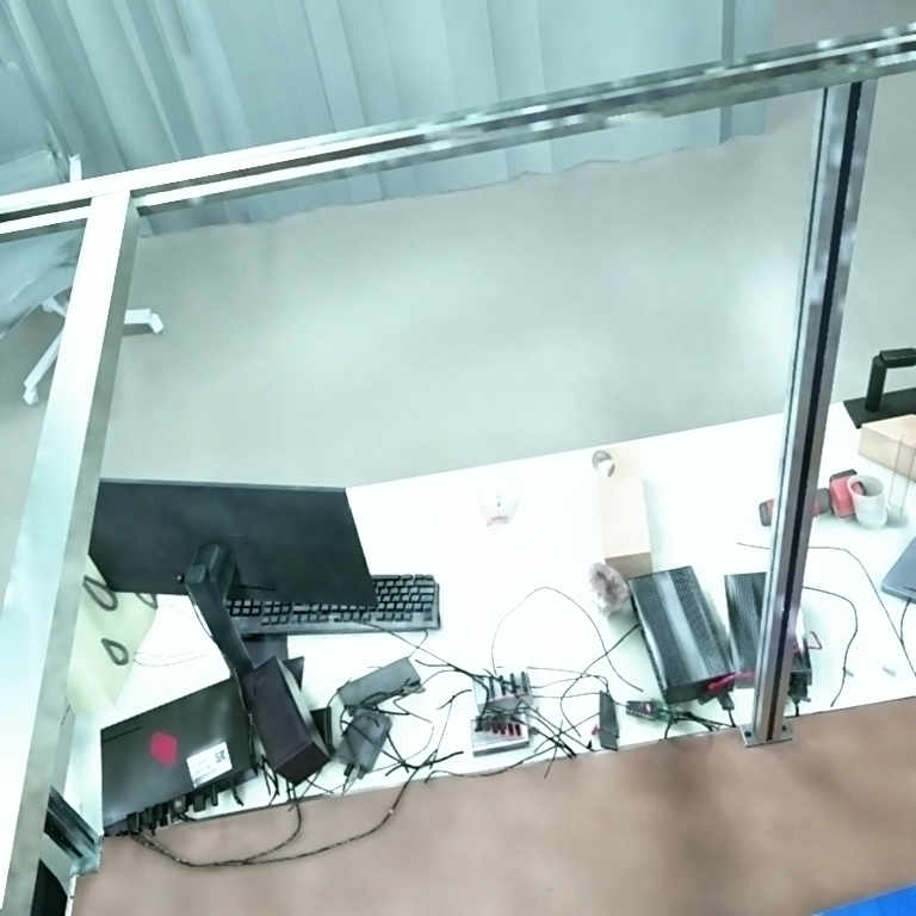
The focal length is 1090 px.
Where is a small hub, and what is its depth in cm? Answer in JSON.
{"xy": [496, 740], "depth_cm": 186.0}
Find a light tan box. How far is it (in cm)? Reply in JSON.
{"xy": [620, 491], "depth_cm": 211.4}
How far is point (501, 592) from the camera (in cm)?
210.8
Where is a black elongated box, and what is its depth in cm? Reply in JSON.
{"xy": [288, 749], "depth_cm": 181.7}
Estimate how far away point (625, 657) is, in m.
1.967
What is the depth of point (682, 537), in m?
2.136
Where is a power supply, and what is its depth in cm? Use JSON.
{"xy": [661, 605], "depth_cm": 196.7}
